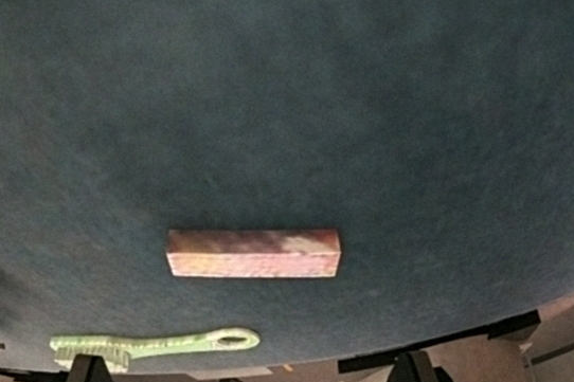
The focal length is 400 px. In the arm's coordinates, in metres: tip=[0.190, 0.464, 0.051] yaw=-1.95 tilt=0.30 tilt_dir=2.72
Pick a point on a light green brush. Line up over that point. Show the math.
Light green brush: at (86, 345)
Where the gripper would land: (251, 216)
Offset right in the picture ≈ -0.110 m
Offset up in the picture ≈ -0.143 m
Picture right, in the arm's axes = (cos(yaw), sin(yaw)) = (cos(-1.95), sin(-1.95)) = (-0.370, -0.929)
Picture up, in the arm's axes = (-sin(yaw), cos(yaw)) = (0.929, -0.370)
Move = offset right * picture right + offset up * picture up = -0.110 * (-0.370, -0.929) + (-0.143) * (0.929, -0.370) = (-0.092, 0.155) m
Goal = tip + move = (0.190, 0.464) + (-0.092, 0.155) = (0.098, 0.619) m
Distance to move = sqrt((-0.092)^2 + 0.155^2) = 0.180 m
Already lined up (within 0.02 m)? 0.180 >= 0.02, so no
